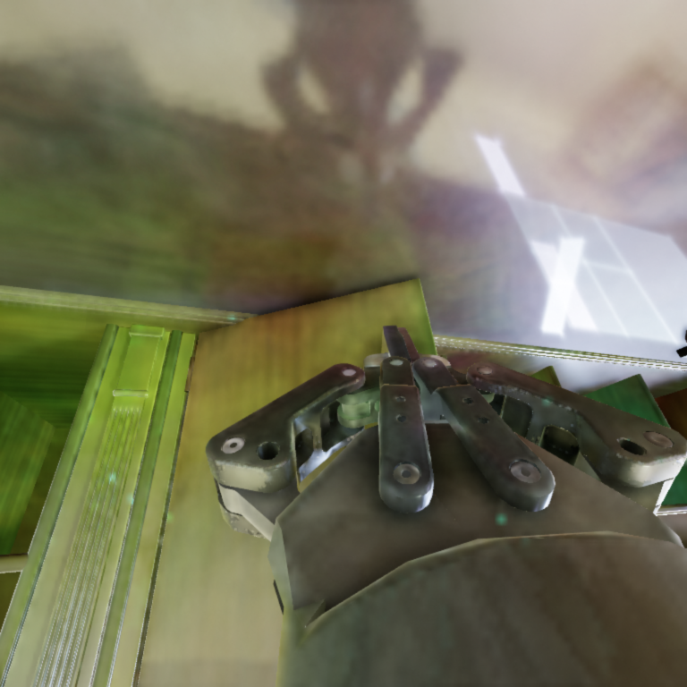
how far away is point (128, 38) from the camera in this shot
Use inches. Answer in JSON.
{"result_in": 3.8}
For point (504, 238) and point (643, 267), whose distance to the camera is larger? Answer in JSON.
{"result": "point (643, 267)"}
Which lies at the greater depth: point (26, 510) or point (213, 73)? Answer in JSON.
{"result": "point (26, 510)"}
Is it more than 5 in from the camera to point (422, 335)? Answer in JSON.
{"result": true}
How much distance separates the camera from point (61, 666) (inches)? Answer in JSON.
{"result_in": 5.3}
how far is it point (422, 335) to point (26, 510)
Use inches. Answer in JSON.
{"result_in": 17.1}
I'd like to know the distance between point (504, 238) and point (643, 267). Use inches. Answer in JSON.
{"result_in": 4.1}
